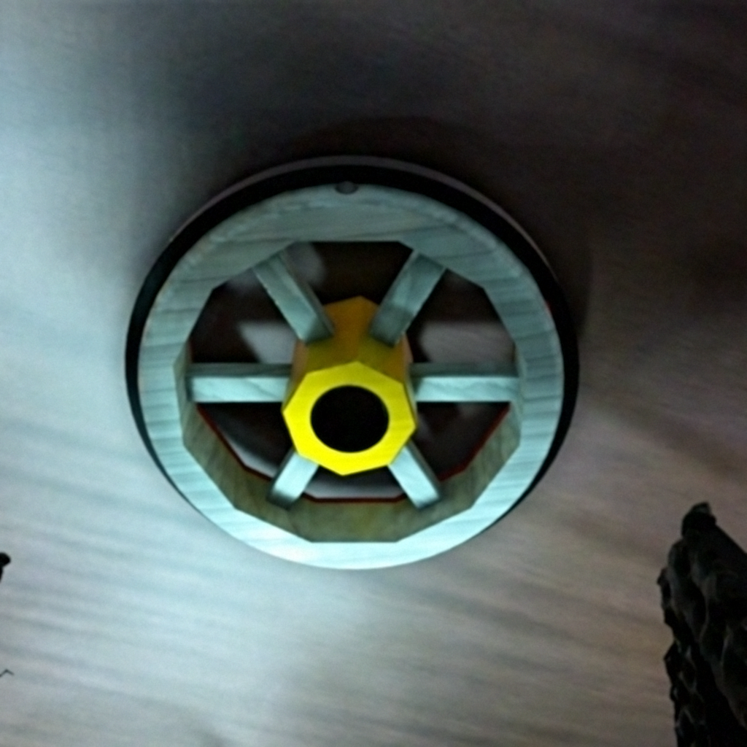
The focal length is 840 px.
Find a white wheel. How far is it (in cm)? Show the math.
Location: (343, 362)
Opposite edges: (143, 411), (558, 340)
Span in pixels = √((558 − 143)² + (411 − 340)²) = 421 px
Actual span ≈ 6.4 cm
Depth = focal length × actual span / span in pixels = 840 × 6.4 / 421 = 12.8 cm
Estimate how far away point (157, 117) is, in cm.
12.8
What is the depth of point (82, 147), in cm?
13.1
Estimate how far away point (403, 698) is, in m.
0.187
